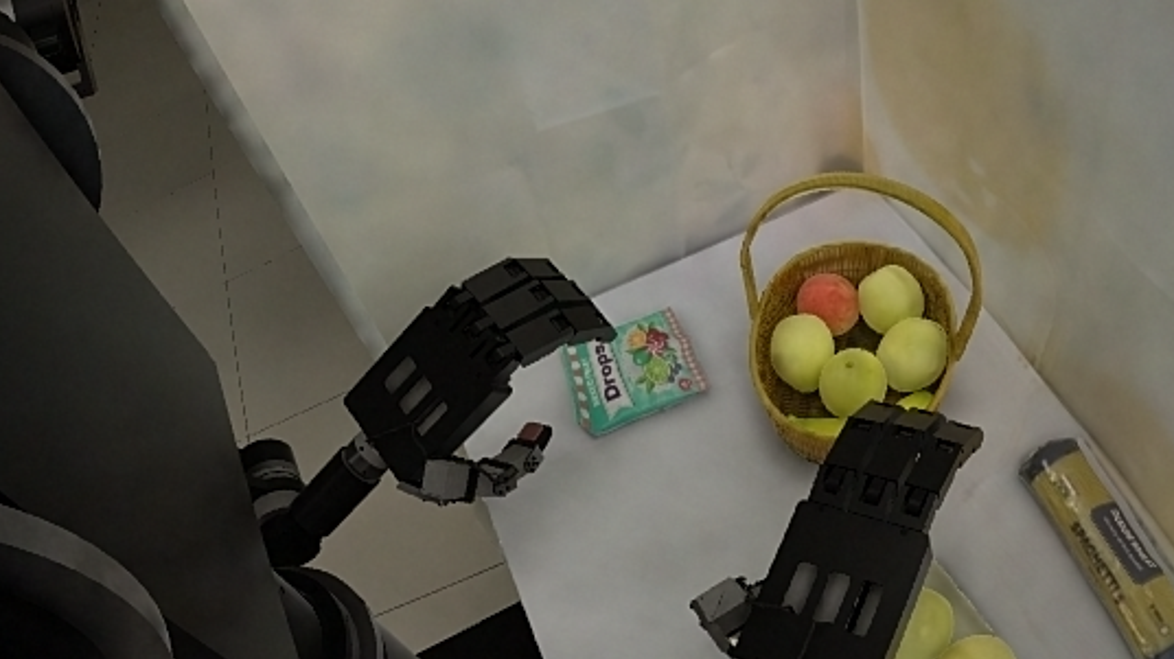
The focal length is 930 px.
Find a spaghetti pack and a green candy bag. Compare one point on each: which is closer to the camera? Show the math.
Spaghetti pack: at (1129, 585), depth ≈ 70.6 cm
Green candy bag: at (634, 386), depth ≈ 103.8 cm
Compare the depths: 70.6 < 103.8
Closer to the camera: spaghetti pack
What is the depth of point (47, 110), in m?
0.513
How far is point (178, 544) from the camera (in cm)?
41.2
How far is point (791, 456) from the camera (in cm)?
94.7
